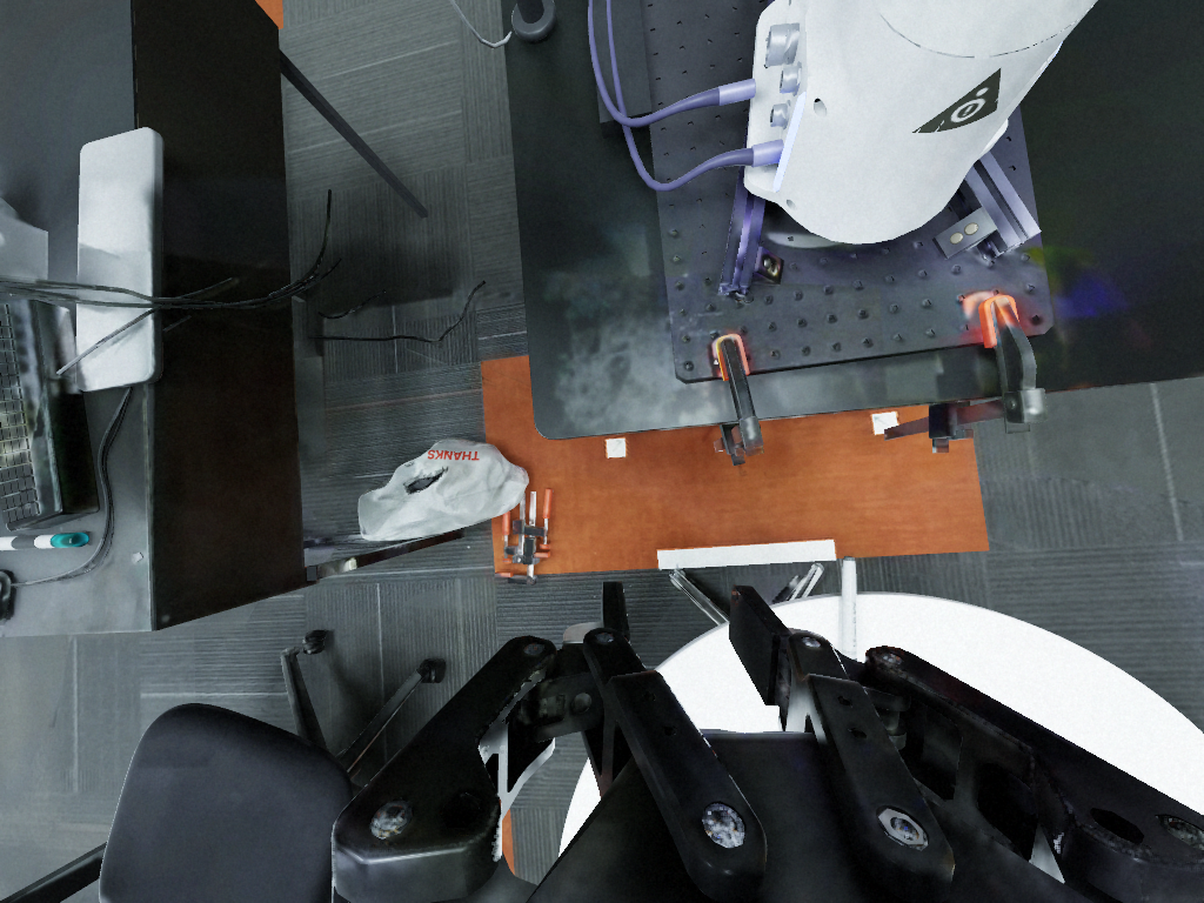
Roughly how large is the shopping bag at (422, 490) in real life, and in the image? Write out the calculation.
Real size ~ 37.3 cm
Opposite edges: (358, 509), (514, 465)
Size in the image = sqrt((514 - 358)**2 + (509 - 465)**2) = 162 px
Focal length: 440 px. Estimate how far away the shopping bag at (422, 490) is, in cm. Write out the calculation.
Distance from the camera = focal length * real size / size in the image = 440 * 37.3 / 162 = 101.3 cm
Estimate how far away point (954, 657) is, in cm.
37.3
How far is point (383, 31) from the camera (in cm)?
137.1
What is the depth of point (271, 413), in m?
0.68
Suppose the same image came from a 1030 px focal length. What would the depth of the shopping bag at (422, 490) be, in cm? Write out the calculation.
Distance from the camera = focal length * real size / size in the image = 1030 * 37.3 / 162 = 237.2 cm
